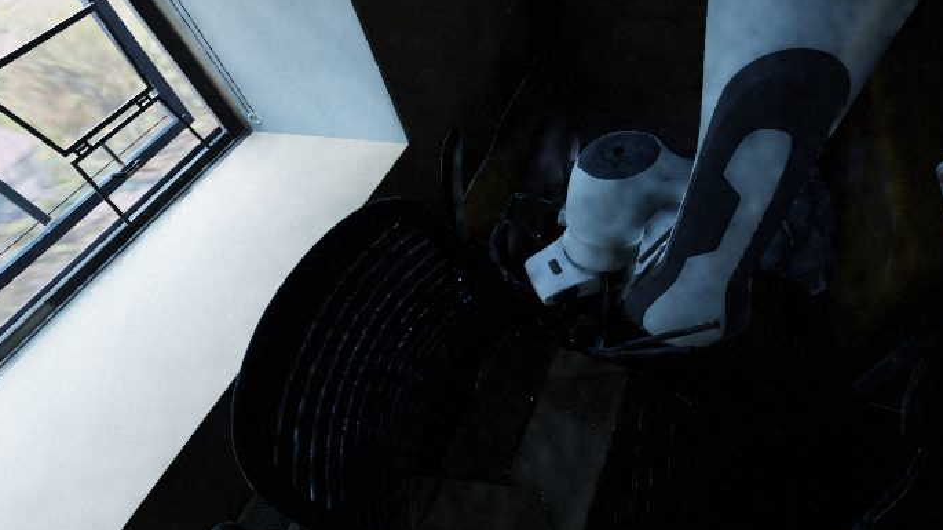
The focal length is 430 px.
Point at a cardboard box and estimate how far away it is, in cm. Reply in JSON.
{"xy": [577, 415], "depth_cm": 63.5}
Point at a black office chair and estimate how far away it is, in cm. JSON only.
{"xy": [424, 416], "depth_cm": 80.0}
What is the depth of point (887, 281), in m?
0.60
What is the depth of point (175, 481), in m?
0.57
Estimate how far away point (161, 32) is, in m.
0.85
